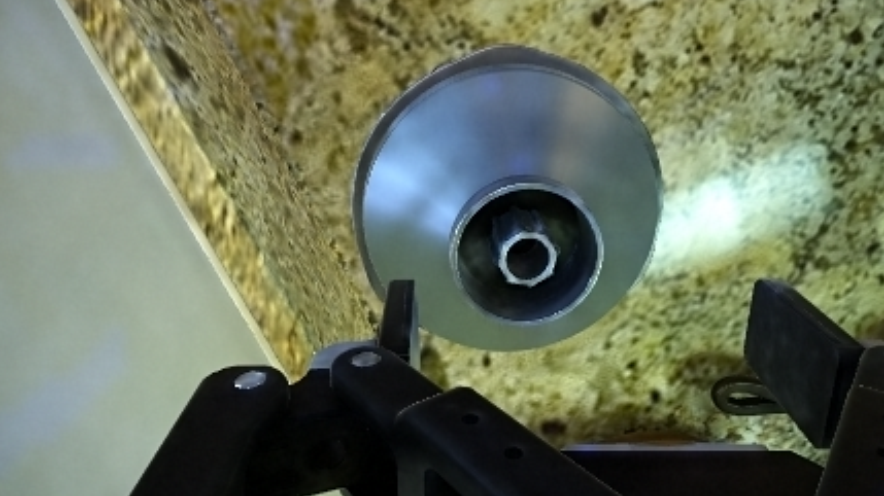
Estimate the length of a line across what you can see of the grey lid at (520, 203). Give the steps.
Real span ≈ 13.1 cm
Opposite edges: (362, 151), (654, 248)
Span in the image = sqrt((654 - 362)^2 + (248 - 151)^2) = 308 px
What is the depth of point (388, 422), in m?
0.098
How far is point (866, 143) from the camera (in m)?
0.406
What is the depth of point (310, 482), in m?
0.112
